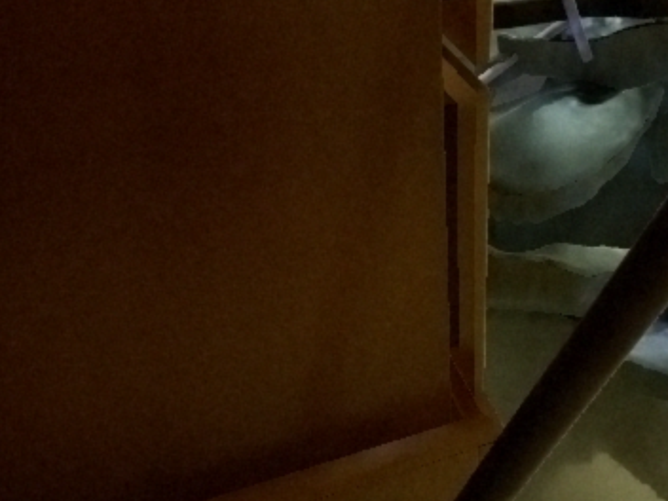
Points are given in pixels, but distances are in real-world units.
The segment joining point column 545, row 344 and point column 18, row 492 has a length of 35.3 centimeters.
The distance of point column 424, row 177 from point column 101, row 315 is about 11.5 centimeters.
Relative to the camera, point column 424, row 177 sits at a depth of 24.7 centimeters.
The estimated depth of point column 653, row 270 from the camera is 16.7 centimeters.
